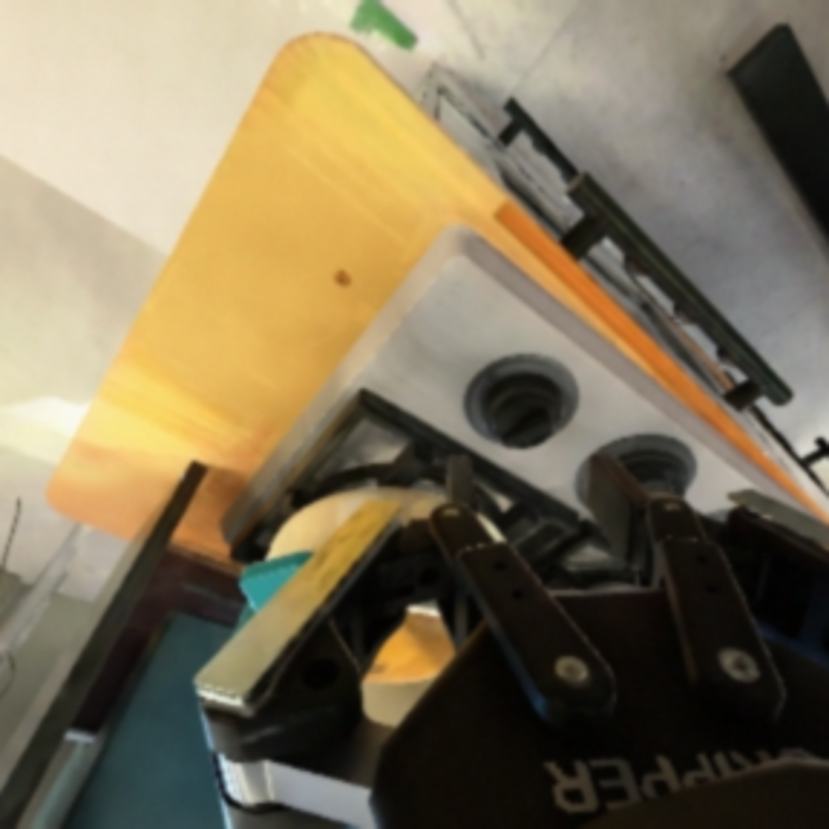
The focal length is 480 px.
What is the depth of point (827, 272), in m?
0.800
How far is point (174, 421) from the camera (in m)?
0.234
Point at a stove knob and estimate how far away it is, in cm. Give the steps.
Location: (525, 418)
Edges: (480, 410), (564, 410)
Apparent size = 564 - 480 = 84 px
Real size ≈ 3.5 cm
Distance from the camera = focal length × real size / apparent size = 480 × 3.5 / 84 = 20.0 cm
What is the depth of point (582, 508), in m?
0.258
